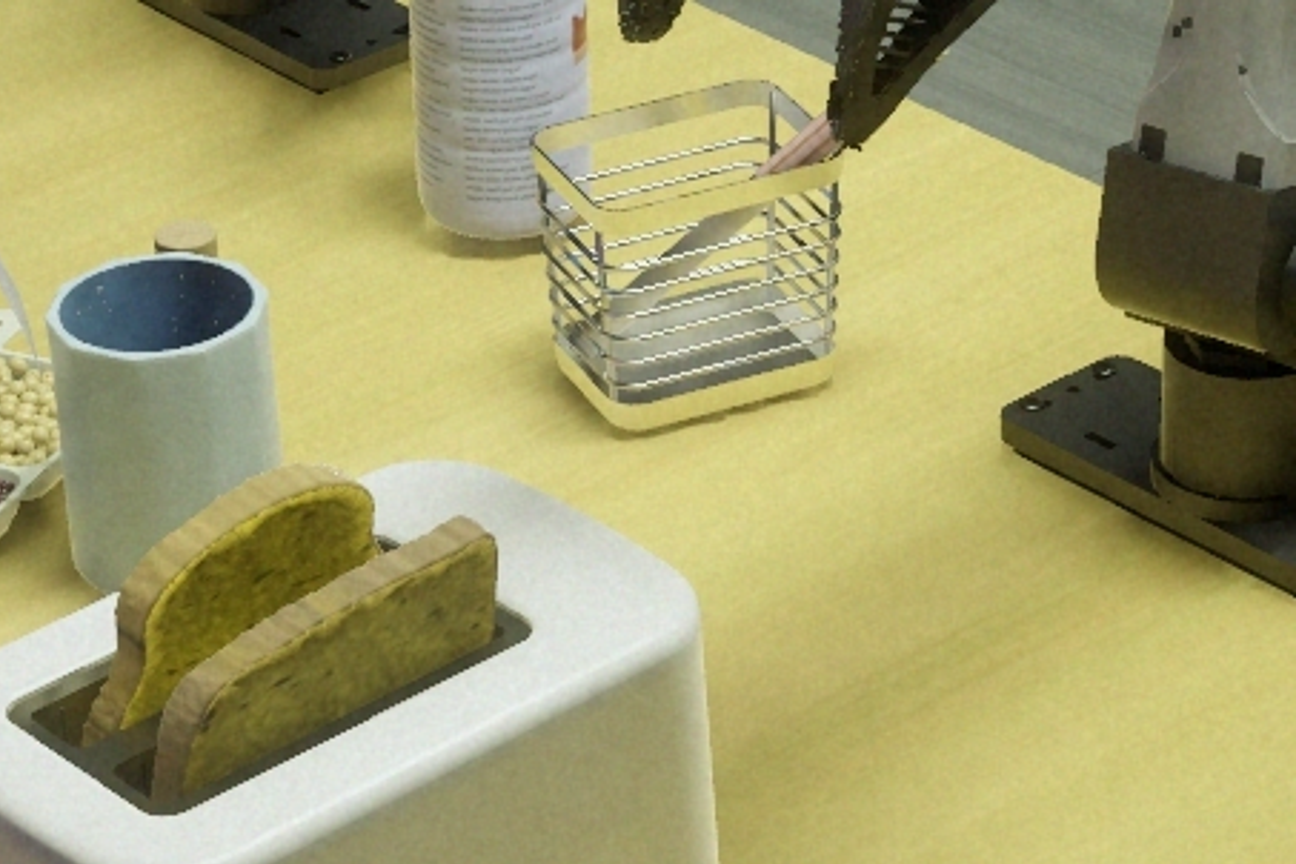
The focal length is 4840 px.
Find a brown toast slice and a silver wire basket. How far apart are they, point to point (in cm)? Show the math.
Brown toast slice: at (347, 619), depth ≈ 141.4 cm
Silver wire basket: at (685, 373), depth ≈ 187.3 cm
Difference across the image ≈ 15.3 cm
Depth difference = 187.3 − 141.4 = 45.9 cm
Distance = √(difference across the image² + depth difference²) = √(15.3² + 45.9²) = 48.4 cm
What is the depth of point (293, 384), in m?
1.938
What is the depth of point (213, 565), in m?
1.428
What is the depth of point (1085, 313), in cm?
194.4
